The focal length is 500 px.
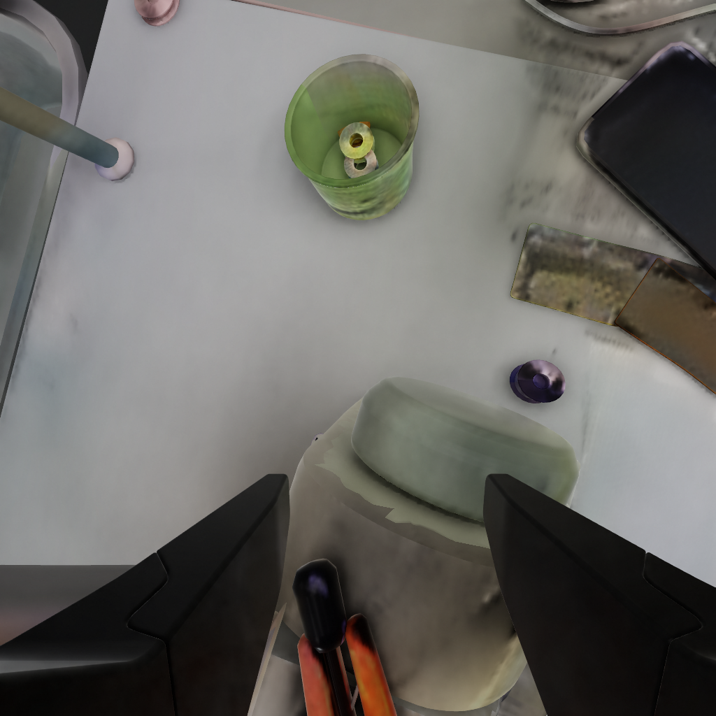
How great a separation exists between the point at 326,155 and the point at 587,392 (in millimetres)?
238

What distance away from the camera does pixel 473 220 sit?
0.334 metres

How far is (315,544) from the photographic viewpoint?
0.143m

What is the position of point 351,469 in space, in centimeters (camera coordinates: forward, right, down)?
(16.7, -0.2, 3.7)

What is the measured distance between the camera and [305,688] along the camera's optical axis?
0.130m

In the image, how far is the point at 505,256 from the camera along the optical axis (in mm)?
331

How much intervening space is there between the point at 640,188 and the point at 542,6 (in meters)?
0.133

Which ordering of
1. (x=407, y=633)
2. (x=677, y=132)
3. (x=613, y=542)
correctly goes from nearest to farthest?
(x=613, y=542)
(x=407, y=633)
(x=677, y=132)

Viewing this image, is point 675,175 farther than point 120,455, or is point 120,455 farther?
point 120,455

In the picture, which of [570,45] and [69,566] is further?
[570,45]

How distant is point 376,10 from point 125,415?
0.349m

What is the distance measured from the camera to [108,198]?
39.0 cm

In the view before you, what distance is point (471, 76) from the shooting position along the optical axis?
332 mm

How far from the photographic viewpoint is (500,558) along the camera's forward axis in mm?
89

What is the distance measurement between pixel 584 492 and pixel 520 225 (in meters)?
0.180

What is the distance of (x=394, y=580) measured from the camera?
0.132 m

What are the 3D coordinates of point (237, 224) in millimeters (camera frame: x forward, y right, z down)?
(369, -89, -98)
